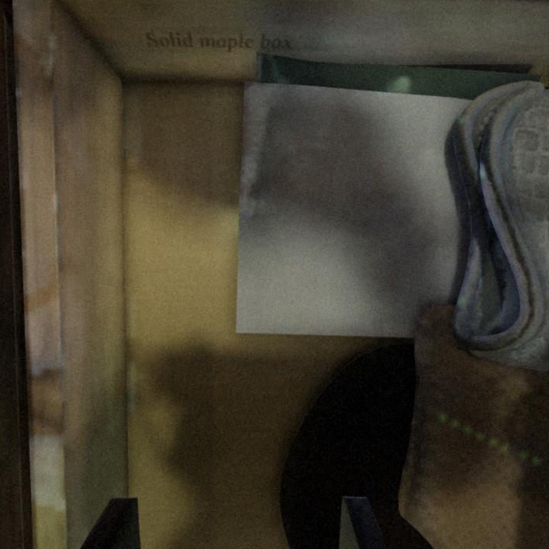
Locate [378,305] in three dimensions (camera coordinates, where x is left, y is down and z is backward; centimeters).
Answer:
(-7.3, 2.2, -19.7)

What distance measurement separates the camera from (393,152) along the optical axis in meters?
0.192

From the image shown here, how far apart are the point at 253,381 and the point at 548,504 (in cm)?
21.7

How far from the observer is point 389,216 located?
194mm

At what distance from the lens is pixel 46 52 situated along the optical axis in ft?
0.430

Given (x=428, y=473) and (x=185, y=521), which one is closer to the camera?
(x=428, y=473)

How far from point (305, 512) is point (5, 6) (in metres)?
0.360

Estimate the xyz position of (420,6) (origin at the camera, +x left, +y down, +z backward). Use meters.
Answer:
(-0.074, -0.137, -0.143)

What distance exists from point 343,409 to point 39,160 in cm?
23.5

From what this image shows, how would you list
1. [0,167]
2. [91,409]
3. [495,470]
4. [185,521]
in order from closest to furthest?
1. [0,167]
2. [91,409]
3. [495,470]
4. [185,521]

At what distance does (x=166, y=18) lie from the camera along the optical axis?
0.483ft

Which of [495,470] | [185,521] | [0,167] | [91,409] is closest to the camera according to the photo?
[0,167]

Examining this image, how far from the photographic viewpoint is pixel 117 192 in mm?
192

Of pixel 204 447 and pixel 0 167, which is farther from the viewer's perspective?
pixel 204 447

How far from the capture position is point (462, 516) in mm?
194

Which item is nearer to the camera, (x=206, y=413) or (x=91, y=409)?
(x=91, y=409)

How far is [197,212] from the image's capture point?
0.664ft

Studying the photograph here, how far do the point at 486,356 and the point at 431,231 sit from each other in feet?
0.293

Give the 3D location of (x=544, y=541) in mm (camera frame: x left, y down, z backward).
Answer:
(-186, 184, -193)

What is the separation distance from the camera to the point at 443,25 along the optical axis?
0.508 ft

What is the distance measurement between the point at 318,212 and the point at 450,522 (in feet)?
0.779

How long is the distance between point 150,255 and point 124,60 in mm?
130

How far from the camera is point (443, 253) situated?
19.9cm
